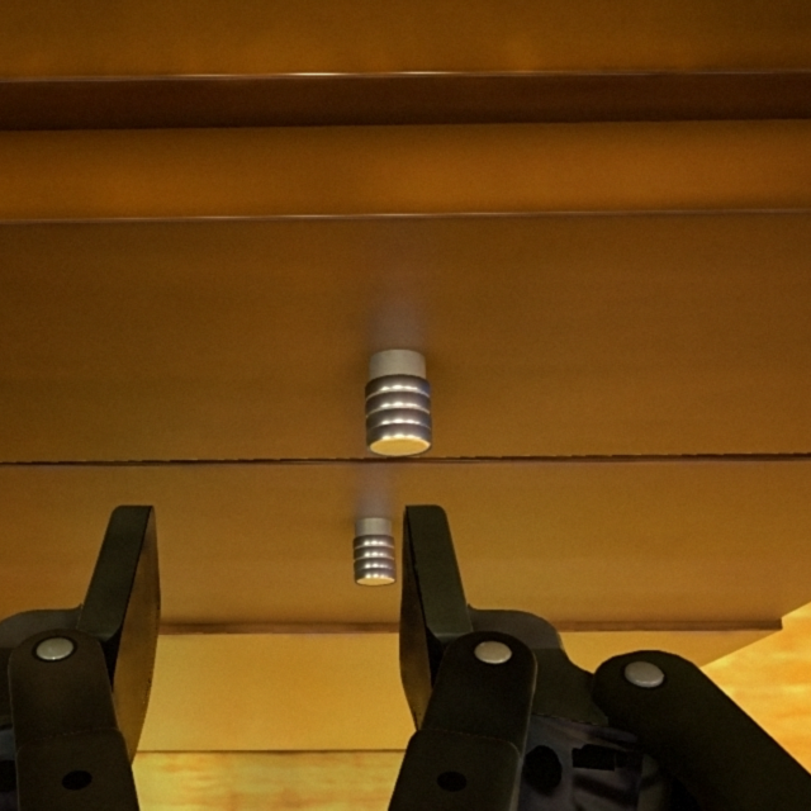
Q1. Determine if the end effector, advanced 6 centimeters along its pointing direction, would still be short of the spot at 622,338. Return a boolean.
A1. False

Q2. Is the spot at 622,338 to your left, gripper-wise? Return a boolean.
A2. False

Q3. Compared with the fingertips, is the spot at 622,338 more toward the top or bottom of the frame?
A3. Top

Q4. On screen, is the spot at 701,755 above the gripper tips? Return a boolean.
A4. False

